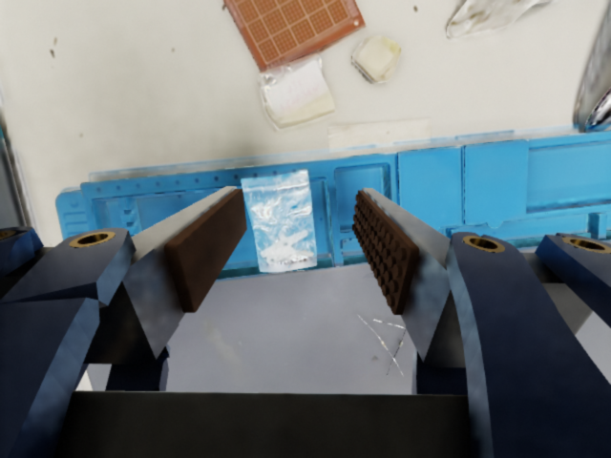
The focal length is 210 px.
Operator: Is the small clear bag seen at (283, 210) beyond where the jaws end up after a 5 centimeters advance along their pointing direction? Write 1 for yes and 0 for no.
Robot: 0
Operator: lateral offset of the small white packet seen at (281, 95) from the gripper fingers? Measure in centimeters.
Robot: 1.3 left
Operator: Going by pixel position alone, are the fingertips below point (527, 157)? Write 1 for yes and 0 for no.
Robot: 1
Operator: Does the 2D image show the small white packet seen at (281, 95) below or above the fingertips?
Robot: above
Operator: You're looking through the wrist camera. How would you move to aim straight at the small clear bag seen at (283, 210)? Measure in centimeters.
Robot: 1.1 left, 1.1 down
